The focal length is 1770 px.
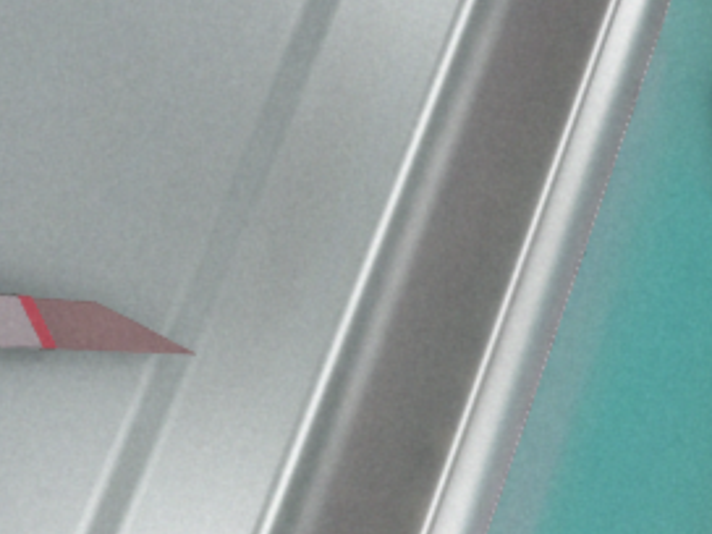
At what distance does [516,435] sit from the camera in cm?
26.5

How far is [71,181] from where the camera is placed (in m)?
0.239

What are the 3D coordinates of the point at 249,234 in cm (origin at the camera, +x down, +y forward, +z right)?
(-0.5, 25.8, -1.5)

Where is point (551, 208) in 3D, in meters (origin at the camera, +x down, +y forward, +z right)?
(-0.009, 0.268, 0.030)

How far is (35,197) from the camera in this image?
236 millimetres

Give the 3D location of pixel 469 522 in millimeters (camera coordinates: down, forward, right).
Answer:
(37, 259, 17)

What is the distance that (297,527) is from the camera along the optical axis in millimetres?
260

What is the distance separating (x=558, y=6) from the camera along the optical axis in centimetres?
27.8

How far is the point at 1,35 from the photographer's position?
0.763 ft

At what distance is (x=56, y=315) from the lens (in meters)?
0.235

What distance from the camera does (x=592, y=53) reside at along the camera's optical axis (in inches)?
10.76

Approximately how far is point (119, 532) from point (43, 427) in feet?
0.064

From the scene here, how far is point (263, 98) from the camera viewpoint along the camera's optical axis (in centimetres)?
25.7
